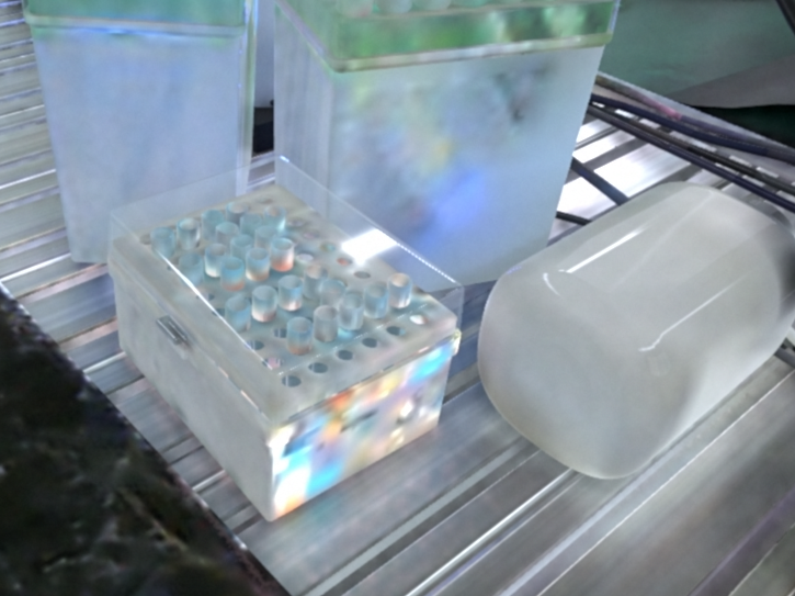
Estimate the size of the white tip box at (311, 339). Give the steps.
Physical size ≈ 13.3 cm
Edge pixels: (181, 185), (401, 446)
Size in pixels = √((401 - 181)² + (446 - 185)²) = 341 px
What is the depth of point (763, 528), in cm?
33.1
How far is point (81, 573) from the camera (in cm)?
29.0
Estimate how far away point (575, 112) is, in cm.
38.5
